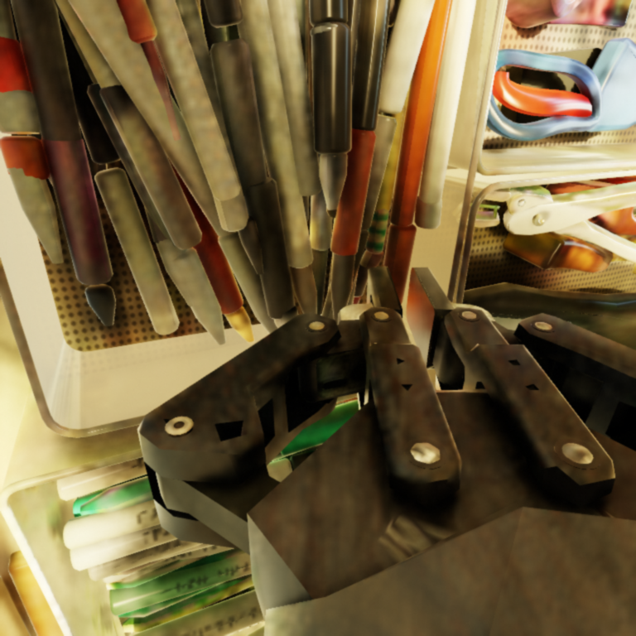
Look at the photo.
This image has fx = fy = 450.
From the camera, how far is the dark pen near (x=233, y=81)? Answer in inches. Around 4.7 inches.
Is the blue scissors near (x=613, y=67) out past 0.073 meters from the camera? yes
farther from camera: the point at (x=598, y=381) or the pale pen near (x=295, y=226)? the pale pen near (x=295, y=226)
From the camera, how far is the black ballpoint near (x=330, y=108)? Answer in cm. The black ballpoint near (x=330, y=108) sits about 13.0 centimeters away.
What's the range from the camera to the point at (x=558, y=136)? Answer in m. I'd estimate 0.221 meters.
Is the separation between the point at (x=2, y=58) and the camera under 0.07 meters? no
